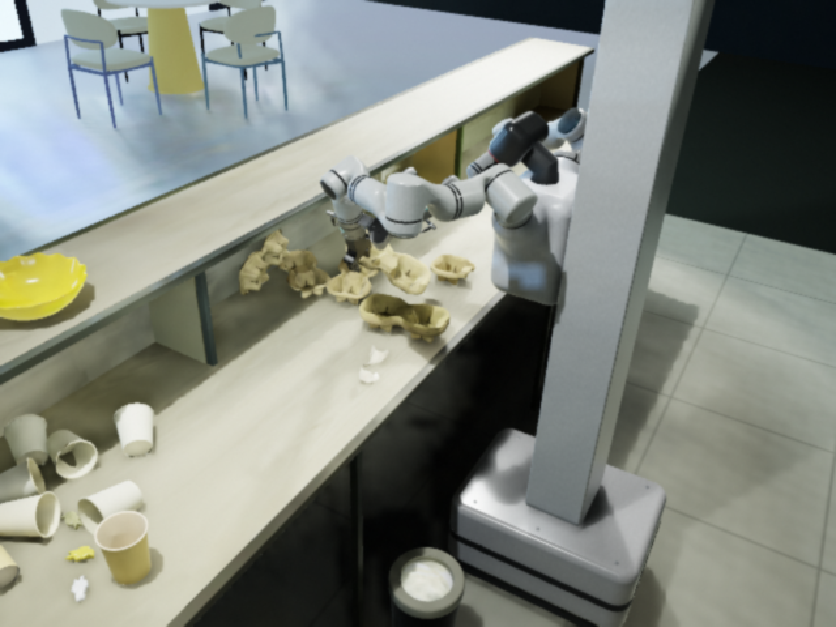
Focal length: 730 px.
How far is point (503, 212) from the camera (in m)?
1.414
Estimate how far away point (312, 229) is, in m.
2.168
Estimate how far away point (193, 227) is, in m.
1.596
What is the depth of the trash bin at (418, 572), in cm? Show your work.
True size: about 18.4 cm
Edge pixels: (389, 587), (465, 587)
Size in the image = 465 - 389 = 76 px
Distance = focal length * true size / size in the image = 730 * 18.4 / 76 = 176.7 cm
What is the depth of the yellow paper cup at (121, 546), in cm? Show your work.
True size: about 11.4 cm
Edge pixels: (119, 512), (125, 584)
Size in the image = sqrt((125 - 119)^2 + (584 - 512)^2) = 72 px
Distance = focal length * true size / size in the image = 730 * 11.4 / 72 = 115.6 cm
